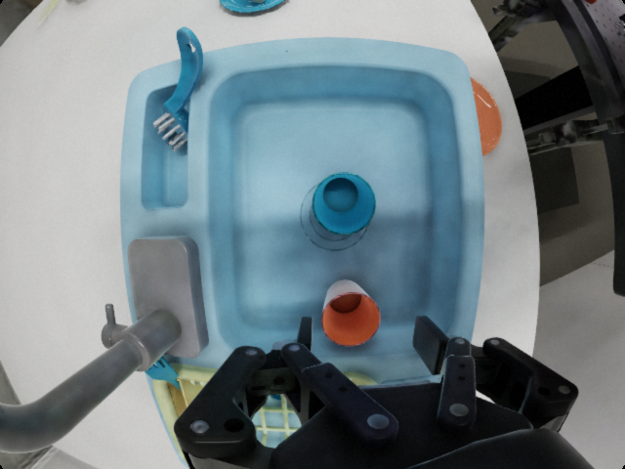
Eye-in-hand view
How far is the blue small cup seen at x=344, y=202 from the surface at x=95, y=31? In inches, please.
19.1 inches.
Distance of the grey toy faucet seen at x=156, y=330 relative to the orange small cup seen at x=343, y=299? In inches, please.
5.8 inches.
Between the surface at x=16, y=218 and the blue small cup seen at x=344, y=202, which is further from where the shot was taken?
The surface at x=16, y=218.
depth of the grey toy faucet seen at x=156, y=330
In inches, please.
5.1 inches.
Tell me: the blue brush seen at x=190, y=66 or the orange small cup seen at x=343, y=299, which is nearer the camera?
The blue brush.
